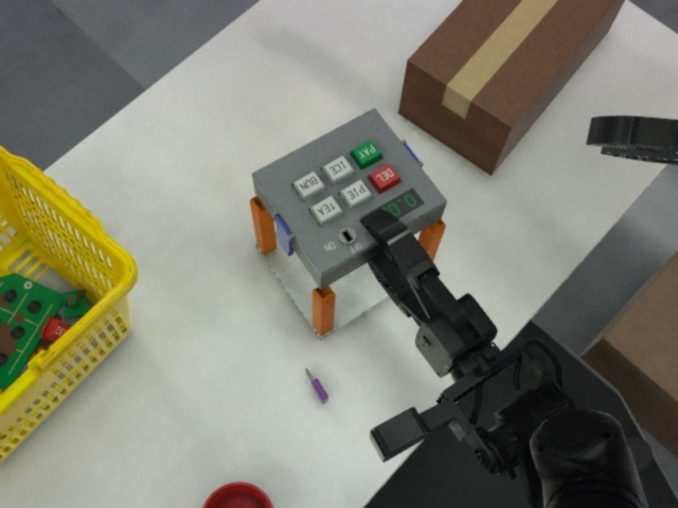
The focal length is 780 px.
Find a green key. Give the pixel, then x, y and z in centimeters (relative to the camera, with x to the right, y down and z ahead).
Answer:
[367, 151], at (3.0, -10.8, 82.4)

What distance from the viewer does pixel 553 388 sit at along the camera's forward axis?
74.8 cm

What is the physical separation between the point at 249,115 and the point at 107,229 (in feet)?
0.81

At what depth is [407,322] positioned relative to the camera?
96.2 cm

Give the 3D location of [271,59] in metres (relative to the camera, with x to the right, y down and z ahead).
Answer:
(-0.096, -0.277, 1.111)

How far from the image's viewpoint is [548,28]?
99.5cm

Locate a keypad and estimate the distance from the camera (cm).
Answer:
(323, 255), 78.2 cm

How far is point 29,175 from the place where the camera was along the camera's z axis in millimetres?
822

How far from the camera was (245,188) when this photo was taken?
3.375 ft

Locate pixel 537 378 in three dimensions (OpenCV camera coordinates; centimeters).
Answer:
(19.5, 12.2, 76.5)

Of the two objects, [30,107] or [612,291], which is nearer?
[612,291]

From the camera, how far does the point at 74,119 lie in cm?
184.5

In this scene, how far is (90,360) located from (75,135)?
3.520 ft

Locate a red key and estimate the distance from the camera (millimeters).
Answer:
[378, 177], 812 millimeters

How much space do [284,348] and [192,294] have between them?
0.14 metres

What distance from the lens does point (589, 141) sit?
2.390 feet

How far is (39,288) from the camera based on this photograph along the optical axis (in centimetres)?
95.3

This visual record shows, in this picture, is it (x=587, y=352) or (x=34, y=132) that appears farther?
(x=34, y=132)

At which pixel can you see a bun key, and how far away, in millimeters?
(310, 189), 804 millimeters

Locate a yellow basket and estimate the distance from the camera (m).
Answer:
(120,309), 0.845 m

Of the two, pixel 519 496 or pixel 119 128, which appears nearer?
pixel 119 128

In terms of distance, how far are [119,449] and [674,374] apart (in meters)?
1.02

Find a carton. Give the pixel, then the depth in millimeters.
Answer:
[497, 69], 968 millimeters
